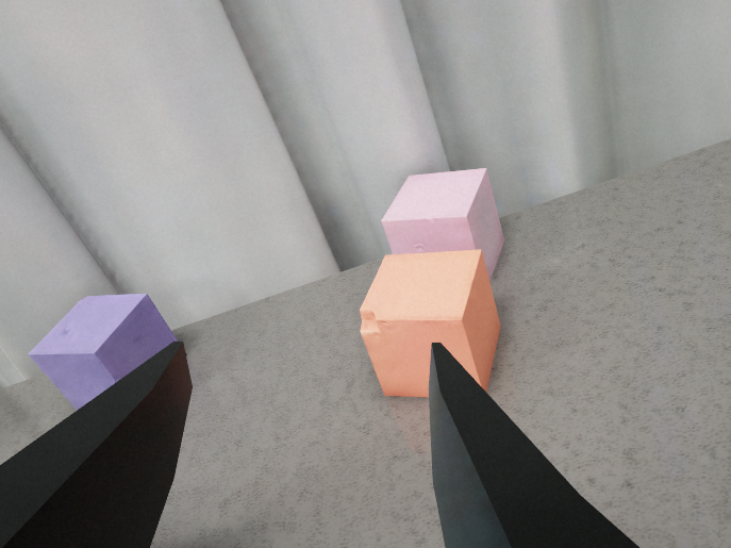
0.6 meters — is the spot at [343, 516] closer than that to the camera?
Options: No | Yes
Yes
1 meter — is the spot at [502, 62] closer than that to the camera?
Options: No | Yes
Yes
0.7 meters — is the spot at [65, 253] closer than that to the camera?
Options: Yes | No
Yes
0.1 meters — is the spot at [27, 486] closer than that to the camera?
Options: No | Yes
Yes
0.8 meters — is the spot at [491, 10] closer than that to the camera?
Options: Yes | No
Yes
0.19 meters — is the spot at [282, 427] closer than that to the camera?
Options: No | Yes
No
